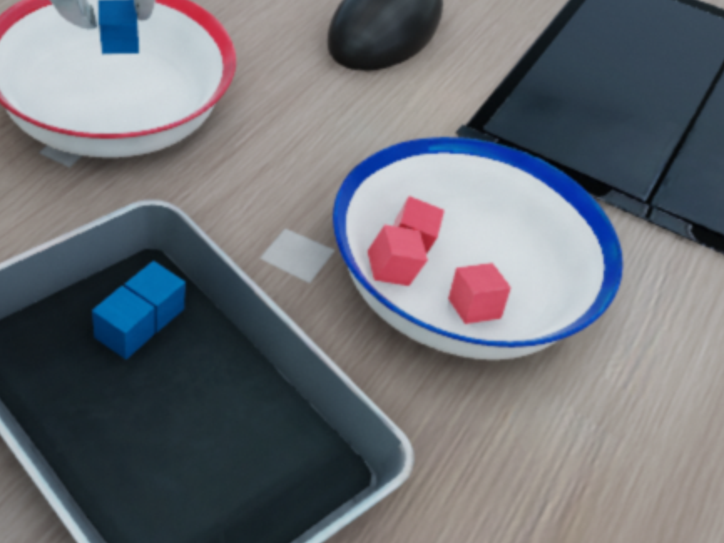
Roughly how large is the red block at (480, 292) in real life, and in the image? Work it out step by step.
True span ≈ 3.2 cm
Endpoints: (448, 297), (511, 288)
Apparent span = √((511 - 448)² + (297 - 288)²) = 64 px
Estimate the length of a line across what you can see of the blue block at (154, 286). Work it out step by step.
True span ≈ 2.8 cm
Endpoints: (141, 270), (177, 315)
Apparent span = √((177 - 141)² + (315 - 270)²) = 58 px
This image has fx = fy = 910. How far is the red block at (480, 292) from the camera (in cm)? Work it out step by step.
Depth = focal length × true span / apparent span = 910 × 3.2 / 64 = 45.5 cm
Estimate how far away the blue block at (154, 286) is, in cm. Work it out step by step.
Depth = focal length × true span / apparent span = 910 × 2.8 / 58 = 43.9 cm
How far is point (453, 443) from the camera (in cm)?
41.3
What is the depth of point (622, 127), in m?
0.558
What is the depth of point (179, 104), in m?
0.534
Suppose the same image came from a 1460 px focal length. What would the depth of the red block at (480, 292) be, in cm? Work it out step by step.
Depth = focal length × true span / apparent span = 1460 × 3.2 / 64 = 73.0 cm
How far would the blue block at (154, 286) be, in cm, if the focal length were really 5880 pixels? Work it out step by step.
Depth = focal length × true span / apparent span = 5880 × 2.8 / 58 = 283.9 cm
